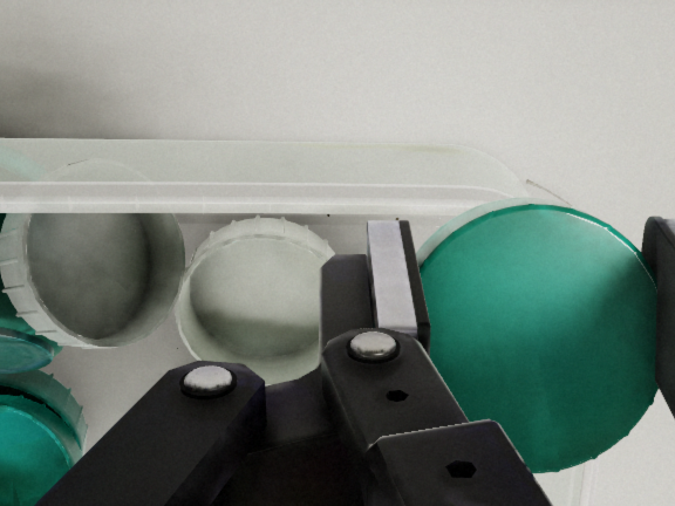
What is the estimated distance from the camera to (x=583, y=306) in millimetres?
158

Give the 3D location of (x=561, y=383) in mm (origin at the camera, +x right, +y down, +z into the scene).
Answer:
(33, 19, 159)

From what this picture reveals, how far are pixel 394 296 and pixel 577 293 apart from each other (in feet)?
0.113

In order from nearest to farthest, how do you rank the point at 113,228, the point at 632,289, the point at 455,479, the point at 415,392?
1. the point at 455,479
2. the point at 415,392
3. the point at 632,289
4. the point at 113,228

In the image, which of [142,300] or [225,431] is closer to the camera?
[225,431]

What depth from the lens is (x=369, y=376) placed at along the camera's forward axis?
117mm

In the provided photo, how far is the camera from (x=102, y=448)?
106 millimetres

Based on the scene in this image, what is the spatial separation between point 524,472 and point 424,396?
0.072ft

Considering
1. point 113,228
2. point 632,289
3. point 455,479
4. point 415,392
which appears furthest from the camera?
point 113,228

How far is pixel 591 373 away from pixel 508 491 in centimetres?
7.3

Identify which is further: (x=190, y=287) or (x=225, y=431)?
(x=190, y=287)

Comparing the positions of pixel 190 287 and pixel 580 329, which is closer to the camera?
pixel 580 329

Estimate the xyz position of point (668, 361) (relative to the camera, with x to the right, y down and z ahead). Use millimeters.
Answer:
(47, 16, 153)

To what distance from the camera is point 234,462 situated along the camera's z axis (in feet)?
0.365

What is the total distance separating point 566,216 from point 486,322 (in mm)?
20

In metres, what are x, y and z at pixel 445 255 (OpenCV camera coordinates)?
(0.016, 0.000, 0.157)

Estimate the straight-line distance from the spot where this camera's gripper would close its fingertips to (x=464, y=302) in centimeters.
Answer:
1.5

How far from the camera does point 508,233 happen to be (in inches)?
6.16

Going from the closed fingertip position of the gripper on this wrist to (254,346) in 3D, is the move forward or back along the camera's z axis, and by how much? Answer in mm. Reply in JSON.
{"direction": "forward", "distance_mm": 93}

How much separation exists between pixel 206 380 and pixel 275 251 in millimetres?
137

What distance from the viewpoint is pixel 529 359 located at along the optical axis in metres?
0.159

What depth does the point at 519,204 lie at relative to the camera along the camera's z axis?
0.517 feet

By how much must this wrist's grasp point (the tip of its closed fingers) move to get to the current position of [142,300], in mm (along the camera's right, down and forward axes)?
(-73, 6, 77)

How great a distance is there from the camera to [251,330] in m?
0.260

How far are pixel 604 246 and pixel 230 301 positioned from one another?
11.9 cm

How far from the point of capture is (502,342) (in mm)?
158
